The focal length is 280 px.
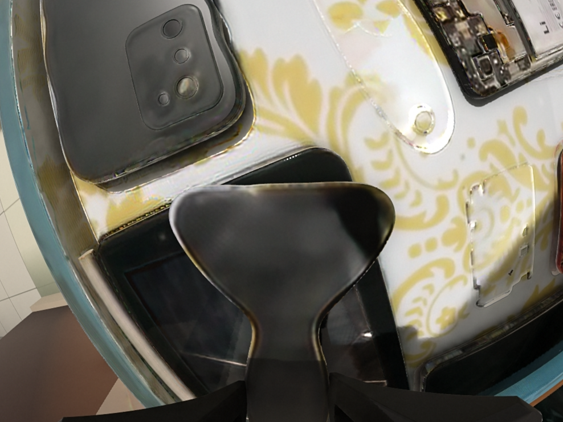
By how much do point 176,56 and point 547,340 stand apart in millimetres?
271

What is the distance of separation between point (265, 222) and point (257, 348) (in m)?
0.044

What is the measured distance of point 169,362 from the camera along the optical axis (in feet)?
0.386

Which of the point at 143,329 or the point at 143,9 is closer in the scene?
the point at 143,9

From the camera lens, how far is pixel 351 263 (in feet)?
0.243

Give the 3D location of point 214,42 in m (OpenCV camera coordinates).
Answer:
(-0.023, -0.056, 0.079)

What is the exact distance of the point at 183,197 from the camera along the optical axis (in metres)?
0.070

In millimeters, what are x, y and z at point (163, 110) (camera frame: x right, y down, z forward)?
(-41, -34, 85)

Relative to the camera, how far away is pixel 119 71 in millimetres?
82

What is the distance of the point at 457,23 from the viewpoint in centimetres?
7.6

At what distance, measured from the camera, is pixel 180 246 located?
10.0cm

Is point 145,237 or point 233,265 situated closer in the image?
point 233,265

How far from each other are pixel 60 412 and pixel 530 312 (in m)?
0.504

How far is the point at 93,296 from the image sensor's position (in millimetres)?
99

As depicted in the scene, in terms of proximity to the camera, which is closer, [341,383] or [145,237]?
[341,383]

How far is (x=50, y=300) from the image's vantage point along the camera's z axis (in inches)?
25.30

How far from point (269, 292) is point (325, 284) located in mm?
16
